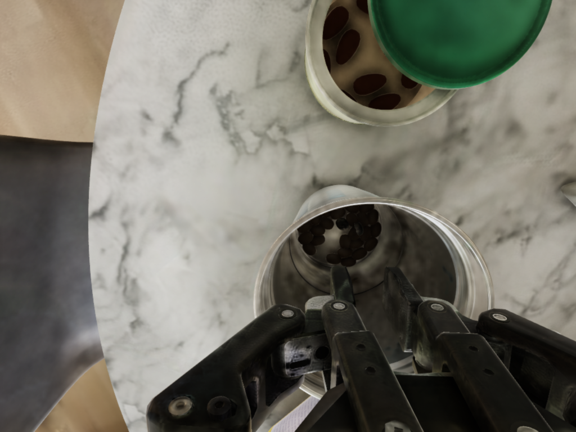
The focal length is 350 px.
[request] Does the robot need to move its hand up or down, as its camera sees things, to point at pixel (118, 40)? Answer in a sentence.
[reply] Go up to aim at pixel (118, 40).
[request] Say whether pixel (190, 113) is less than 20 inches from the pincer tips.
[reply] Yes
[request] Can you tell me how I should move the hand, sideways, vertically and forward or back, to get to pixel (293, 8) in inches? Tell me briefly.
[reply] About 1.4 inches left, 5.8 inches up and 3.7 inches forward.
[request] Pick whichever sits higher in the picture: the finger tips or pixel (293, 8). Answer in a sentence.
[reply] In the picture, pixel (293, 8) appears higher than the finger tips.
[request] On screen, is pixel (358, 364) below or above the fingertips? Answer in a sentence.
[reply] In the photo, pixel (358, 364) is below the fingertips.
